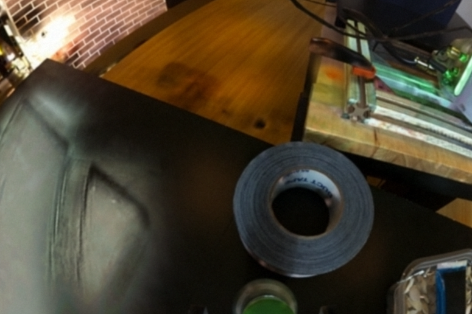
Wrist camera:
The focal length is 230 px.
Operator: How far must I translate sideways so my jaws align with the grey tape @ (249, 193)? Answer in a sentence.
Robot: It comes to 1.5 cm to the left.
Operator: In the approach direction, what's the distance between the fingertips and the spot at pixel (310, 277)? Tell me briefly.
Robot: Approx. 11.1 cm.
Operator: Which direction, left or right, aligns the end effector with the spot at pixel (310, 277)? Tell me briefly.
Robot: Right!
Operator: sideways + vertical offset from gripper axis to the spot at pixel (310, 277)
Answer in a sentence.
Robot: The sideways and vertical offset from the gripper's axis to the spot at pixel (310, 277) is 5.3 cm to the right and 9.5 cm down.
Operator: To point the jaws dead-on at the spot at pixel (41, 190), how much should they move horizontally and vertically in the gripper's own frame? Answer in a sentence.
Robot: The gripper should go 39.2 cm to the left and 3.3 cm down.
